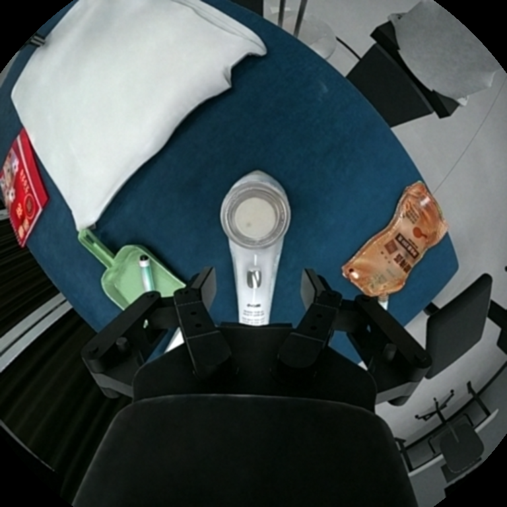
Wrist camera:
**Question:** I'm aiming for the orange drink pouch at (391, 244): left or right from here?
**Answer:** Looks like right.

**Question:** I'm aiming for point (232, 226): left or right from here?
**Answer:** Looks like left.

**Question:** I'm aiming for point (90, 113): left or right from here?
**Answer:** Looks like left.

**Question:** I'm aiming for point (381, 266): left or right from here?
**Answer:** Looks like right.

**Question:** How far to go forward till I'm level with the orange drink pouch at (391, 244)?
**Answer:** Around 11.3 centimetres to go.

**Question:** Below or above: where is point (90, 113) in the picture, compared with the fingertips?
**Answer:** In the picture, point (90, 113) is above the fingertips.

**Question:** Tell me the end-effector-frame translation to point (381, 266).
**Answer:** It's 17.4 centimetres right, 3.2 centimetres down and 11.2 centimetres forward in the gripper's frame.

